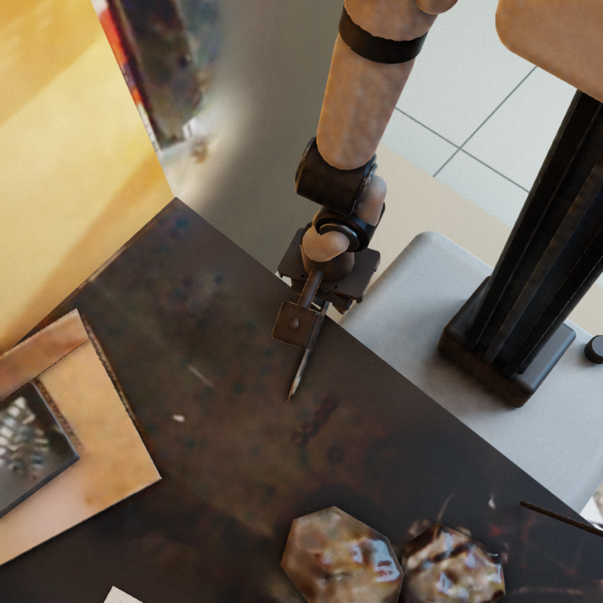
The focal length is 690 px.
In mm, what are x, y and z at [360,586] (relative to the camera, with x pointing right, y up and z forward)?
(58, -280, 677)

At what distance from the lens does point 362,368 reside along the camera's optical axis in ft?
2.693

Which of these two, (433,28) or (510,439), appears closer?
(510,439)

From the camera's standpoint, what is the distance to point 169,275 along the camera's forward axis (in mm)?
883

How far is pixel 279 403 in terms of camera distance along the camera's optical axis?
2.650 feet

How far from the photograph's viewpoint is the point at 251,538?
747 millimetres

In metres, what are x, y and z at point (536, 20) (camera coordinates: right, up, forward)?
(0.124, 0.148, 0.363)

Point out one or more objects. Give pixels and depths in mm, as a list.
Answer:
- crumpled wrapping (320, 556): 688 mm

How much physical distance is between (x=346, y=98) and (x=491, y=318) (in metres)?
0.492

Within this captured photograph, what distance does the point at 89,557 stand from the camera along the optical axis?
2.445ft

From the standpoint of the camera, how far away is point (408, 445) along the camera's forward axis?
2.562 feet

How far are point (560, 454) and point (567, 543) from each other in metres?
0.320

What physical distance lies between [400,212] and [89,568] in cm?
96.2

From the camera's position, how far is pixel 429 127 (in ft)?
5.063

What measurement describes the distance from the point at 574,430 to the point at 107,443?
0.686 metres

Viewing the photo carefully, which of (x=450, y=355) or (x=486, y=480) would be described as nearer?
(x=486, y=480)

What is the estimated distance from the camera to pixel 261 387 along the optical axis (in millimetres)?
816

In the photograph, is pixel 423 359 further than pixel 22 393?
Yes
